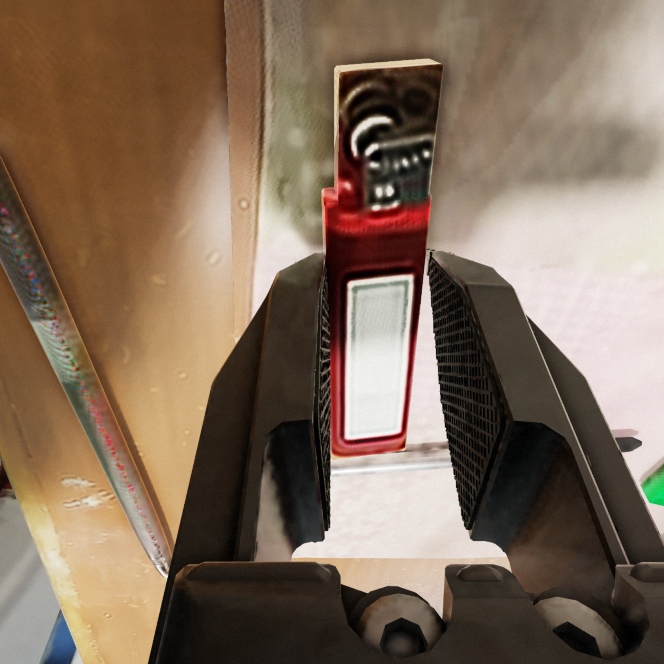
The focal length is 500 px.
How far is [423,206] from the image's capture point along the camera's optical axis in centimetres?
8.7

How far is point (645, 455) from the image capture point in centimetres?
16.5

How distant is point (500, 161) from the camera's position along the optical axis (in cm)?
10.4

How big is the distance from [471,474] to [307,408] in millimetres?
28

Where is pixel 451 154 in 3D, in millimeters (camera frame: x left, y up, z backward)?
(-25, 37, -103)

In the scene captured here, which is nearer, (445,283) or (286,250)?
(445,283)

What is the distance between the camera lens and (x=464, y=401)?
0.072 m

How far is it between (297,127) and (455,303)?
0.161 ft

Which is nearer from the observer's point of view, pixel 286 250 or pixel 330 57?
pixel 330 57

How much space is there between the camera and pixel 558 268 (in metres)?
0.121

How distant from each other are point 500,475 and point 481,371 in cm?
1.3

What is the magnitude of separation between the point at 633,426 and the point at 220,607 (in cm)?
16.4

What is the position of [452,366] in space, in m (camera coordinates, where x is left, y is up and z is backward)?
(-0.019, -0.005, -0.080)

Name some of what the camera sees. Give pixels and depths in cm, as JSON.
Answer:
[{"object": "red rectangular block", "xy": [364, 225], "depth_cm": 8.8}, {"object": "long grey rod", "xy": [64, 350], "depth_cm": 12.1}]

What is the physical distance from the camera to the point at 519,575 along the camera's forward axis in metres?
0.067

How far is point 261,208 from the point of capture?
10.8 centimetres

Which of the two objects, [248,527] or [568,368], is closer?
[248,527]

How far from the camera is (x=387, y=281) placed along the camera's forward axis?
0.313ft
